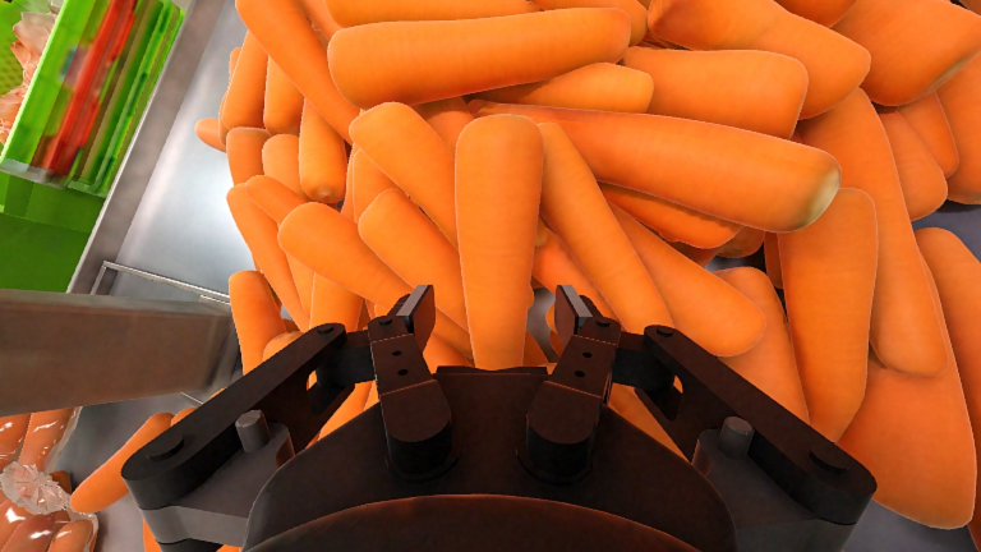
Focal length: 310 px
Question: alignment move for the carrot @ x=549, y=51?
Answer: 0.030 m right / 0.125 m up

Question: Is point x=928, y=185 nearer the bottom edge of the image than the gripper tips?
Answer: no

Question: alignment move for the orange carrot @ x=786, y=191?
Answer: 0.130 m right / 0.054 m up

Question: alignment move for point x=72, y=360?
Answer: 0.392 m left / 0.105 m down

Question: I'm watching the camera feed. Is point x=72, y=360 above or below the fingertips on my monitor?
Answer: below

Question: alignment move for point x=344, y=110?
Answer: 0.143 m left / 0.115 m up

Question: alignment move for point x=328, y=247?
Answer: 0.108 m left / 0.015 m up

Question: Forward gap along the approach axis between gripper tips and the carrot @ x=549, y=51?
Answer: 0.066 m

